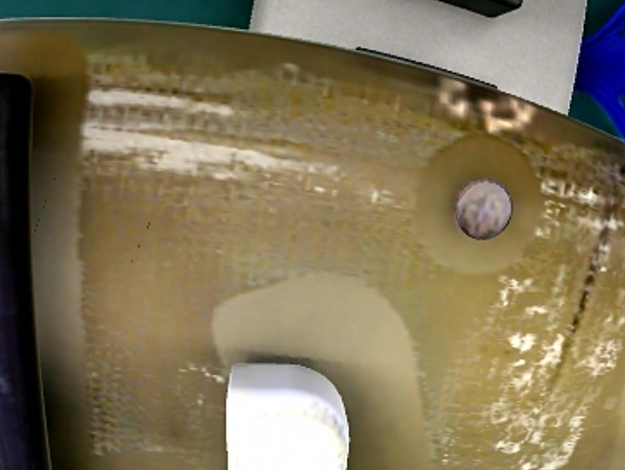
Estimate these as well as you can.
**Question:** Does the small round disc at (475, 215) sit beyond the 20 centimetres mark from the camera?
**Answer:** No

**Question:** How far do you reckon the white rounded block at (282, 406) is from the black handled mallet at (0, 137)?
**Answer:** 9.0 centimetres

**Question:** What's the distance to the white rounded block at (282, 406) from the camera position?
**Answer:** 10.7 centimetres

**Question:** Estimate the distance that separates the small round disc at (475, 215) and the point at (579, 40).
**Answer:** 67.9 centimetres

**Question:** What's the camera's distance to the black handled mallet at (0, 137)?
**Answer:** 9.3 centimetres

